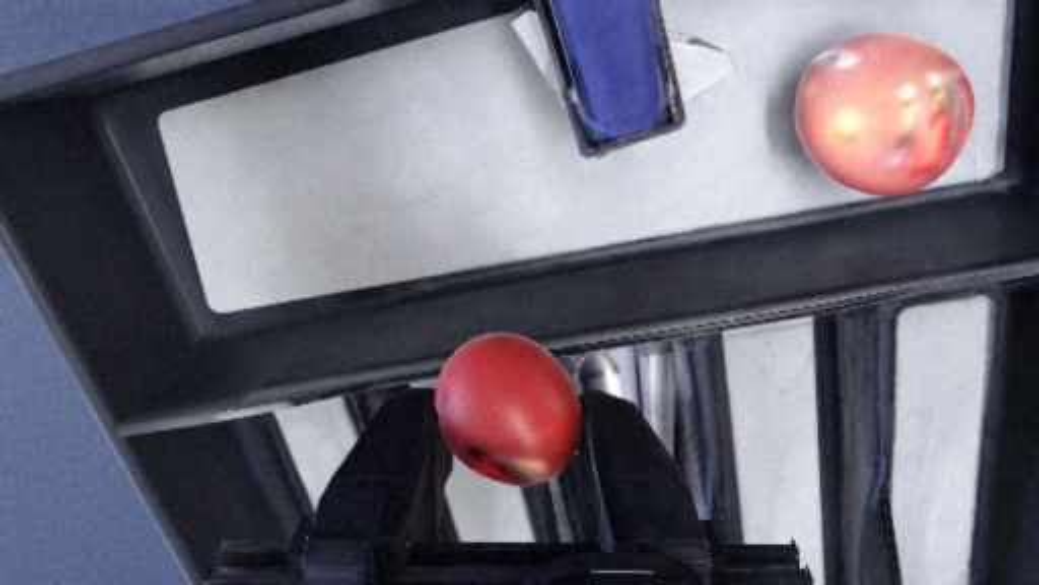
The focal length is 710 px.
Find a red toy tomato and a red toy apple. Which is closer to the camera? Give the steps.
Red toy tomato: at (871, 137), depth ~ 18.2 cm
Red toy apple: at (488, 429), depth ~ 13.9 cm
Comparison: 13.9 < 18.2
Answer: red toy apple
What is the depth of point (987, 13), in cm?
20.6
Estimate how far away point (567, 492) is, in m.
0.283
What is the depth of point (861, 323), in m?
0.238
